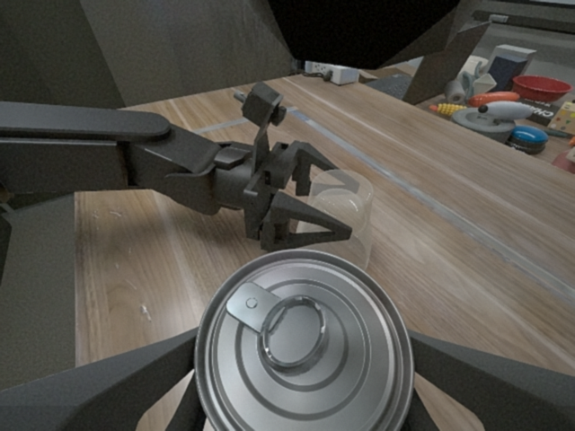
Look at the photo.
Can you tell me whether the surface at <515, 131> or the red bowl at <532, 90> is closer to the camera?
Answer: The surface at <515, 131>, by the look of it.
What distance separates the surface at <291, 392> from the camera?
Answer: I'd estimate 7.3 centimeters.
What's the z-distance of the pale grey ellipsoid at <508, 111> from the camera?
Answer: Approximately 62.1 centimeters.
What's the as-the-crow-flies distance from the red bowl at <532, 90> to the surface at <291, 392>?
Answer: It comes to 112.9 centimeters.
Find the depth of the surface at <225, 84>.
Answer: Around 180.0 centimeters.
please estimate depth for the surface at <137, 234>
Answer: Roughly 35.0 centimeters from the viewpoint.
